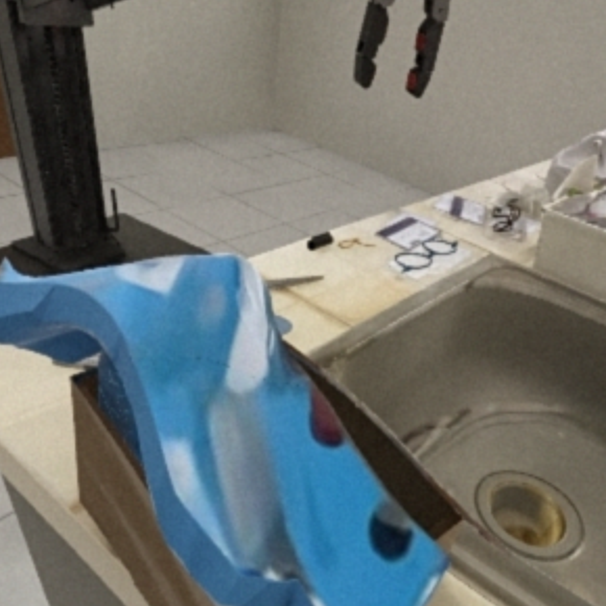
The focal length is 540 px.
(1) Compute the depth of point (360, 592) in camera coordinates.
Solution: 154 millimeters
(2) Compute the depth of point (439, 504) in camera coordinates.
Solution: 226 millimeters
(3) Compute the depth of point (65, 260) in camera coordinates.
Solution: 1336 millimeters
(4) Compute the depth of point (180, 335) in camera coordinates.
Solution: 212 millimeters
(5) Compute the depth of point (366, 435) in camera coordinates.
Solution: 263 millimeters
(6) Compute the depth of point (377, 485) in camera coordinates.
Solution: 203 millimeters
(7) What's the distance from my viewpoint to point (264, 527)?
Solution: 159 millimeters
